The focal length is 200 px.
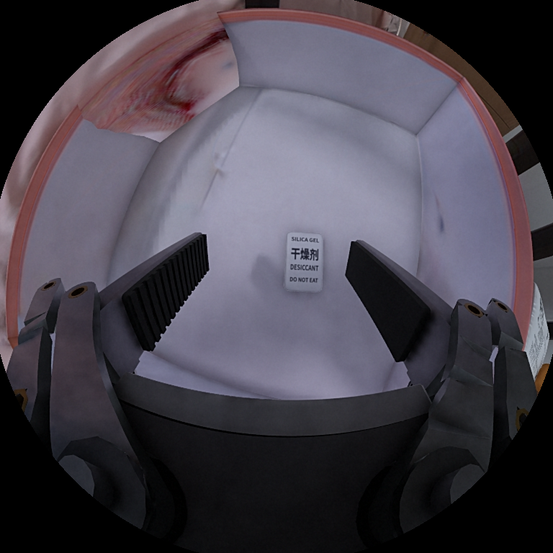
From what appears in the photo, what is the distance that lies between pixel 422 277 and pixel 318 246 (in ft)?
0.318

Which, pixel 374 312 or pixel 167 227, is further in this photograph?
pixel 167 227

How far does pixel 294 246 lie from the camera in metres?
0.145

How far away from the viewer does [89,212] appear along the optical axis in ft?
0.351

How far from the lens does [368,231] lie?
15.0 cm

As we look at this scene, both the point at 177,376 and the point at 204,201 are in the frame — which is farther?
the point at 204,201

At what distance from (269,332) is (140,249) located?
0.136m

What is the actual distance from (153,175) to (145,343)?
0.183 m

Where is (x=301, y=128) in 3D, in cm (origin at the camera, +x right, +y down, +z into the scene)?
(2.5, -14.6, 15.7)

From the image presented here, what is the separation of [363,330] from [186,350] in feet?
0.480

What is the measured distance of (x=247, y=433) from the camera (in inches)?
0.67

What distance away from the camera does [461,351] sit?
0.020m

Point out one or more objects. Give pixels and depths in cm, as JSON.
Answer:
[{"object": "small white desiccant sachet", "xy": [302, 276], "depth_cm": 14.3}]

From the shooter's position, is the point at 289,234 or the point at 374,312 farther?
the point at 289,234

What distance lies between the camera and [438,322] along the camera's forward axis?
0.037 meters

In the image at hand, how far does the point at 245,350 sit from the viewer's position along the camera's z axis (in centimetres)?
14.5

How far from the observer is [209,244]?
150 millimetres

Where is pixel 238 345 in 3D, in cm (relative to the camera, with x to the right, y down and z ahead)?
(-2.9, 5.4, 14.5)
